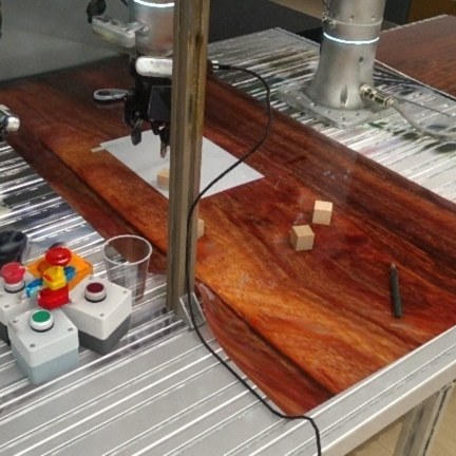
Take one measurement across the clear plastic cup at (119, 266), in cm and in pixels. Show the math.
Actual span ~ 6.5 cm
Opposite edges: (104, 264), (147, 272)
Span in pixels = sqrt((147 - 104)**2 + (272 - 264)**2) = 44 px
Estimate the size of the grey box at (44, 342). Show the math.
Actual span ~ 9.3 cm
Opposite edges: (31, 309), (58, 374)
Span in pixels = sqrt((58 - 31)**2 + (374 - 309)**2) = 70 px
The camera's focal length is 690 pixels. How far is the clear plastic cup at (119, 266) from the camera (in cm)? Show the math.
Depth = focal length * actual span / span in pixels = 690 * 6.5 / 44 = 101.9 cm
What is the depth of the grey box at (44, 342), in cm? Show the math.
Depth = focal length * actual span / span in pixels = 690 * 9.3 / 70 = 91.7 cm
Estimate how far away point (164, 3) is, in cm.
109.1
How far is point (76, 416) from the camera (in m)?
0.856
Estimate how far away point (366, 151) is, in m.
1.460
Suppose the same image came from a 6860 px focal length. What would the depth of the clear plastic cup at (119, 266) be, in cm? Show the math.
Depth = focal length * actual span / span in pixels = 6860 * 6.5 / 44 = 1013.4 cm
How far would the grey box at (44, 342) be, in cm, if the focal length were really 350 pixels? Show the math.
Depth = focal length * actual span / span in pixels = 350 * 9.3 / 70 = 46.5 cm
